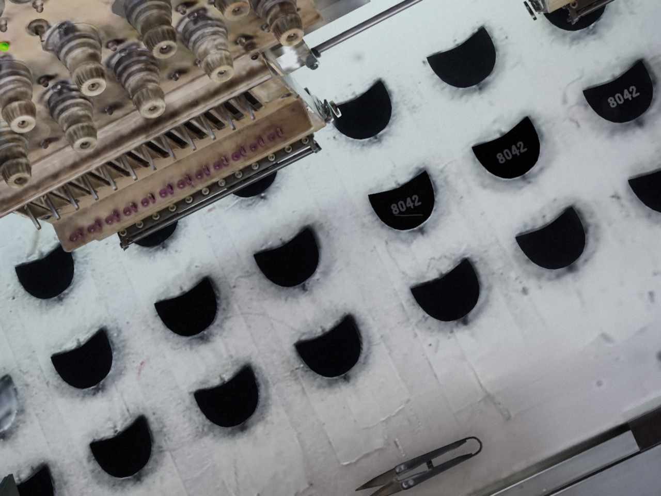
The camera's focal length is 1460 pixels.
Prompt: What's the camera depth reading for the spot at (624,13)? Reply in plain English.
Response: I'd say 119.7 cm.

Prompt: Please verify whether the lens is less than 65 cm from the spot at (580,408).
Response: no

Prompt: At what distance from the camera does the spot at (597,396) appear? Reply in plain English.
Response: Maybe 116.2 cm.

Prompt: Camera-to-spot at (240,199) range? Reply in plain English.
Response: Maybe 123.9 cm.

Prompt: Range to the spot at (502,466)? Reply in plain English.
Response: Approximately 116.9 cm.

